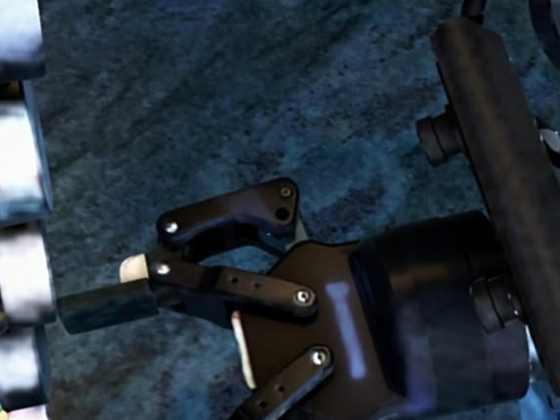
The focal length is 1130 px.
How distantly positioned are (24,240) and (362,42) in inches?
14.98

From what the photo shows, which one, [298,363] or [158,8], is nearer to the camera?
[298,363]

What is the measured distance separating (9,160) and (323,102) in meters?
0.376

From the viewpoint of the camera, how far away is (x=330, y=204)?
0.597 meters

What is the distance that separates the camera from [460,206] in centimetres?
61.0

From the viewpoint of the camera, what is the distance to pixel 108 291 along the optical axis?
0.440 metres

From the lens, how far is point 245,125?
618 mm

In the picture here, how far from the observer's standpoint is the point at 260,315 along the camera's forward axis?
430 mm

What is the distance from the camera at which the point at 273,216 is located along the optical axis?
0.450 metres

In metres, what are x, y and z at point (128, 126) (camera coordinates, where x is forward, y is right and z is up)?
(0.605, -0.081, 0.045)

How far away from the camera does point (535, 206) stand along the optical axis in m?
0.344

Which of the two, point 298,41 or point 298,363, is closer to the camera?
point 298,363

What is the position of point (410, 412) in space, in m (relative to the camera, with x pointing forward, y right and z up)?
(0.412, 0.048, -0.074)

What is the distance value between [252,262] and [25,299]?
0.250 meters

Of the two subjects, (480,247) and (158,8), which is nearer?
(480,247)

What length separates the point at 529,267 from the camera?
1.101 ft

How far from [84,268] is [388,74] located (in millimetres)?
218

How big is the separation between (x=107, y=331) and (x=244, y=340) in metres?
0.128

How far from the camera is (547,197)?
34.8 cm

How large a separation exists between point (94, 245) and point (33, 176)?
0.284m

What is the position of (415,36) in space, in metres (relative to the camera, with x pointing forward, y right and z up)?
(0.677, 0.080, 0.102)
